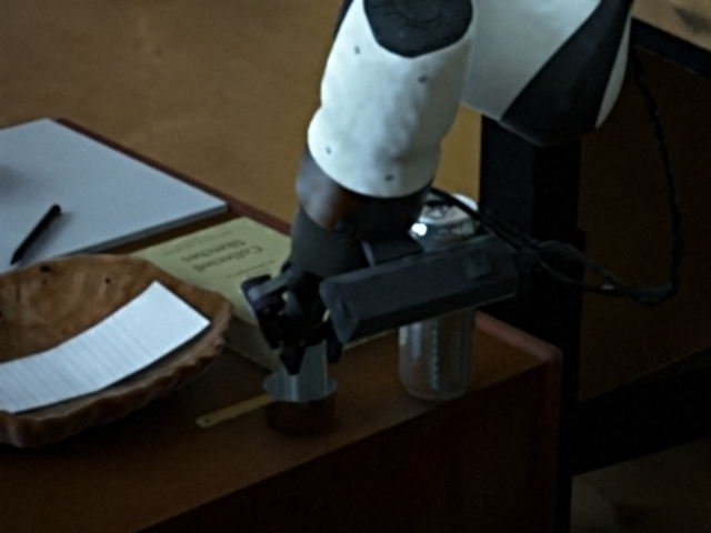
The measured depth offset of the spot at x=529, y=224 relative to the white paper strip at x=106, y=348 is 0.27m.
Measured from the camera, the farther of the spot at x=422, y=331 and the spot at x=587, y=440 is the spot at x=587, y=440.
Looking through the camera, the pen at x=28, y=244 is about 1.83m away.
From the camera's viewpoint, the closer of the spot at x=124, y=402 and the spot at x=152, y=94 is the spot at x=124, y=402.
